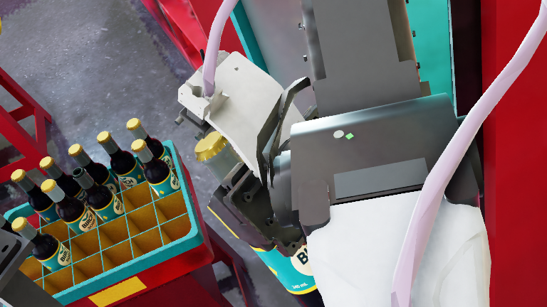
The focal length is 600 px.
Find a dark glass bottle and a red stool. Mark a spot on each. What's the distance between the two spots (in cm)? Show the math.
Dark glass bottle: pixel (72, 211), depth ≈ 117.4 cm
Red stool: pixel (20, 141), depth ≈ 208.0 cm
Difference across the image ≈ 51.1 cm
Depth difference = 208.0 − 117.4 = 90.6 cm
Straight-line distance = √(difference across the image² + depth difference²) = √(51.1² + 90.6²) = 104.0 cm
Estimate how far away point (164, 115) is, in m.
2.229
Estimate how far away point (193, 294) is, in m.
1.238
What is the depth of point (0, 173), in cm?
214.1
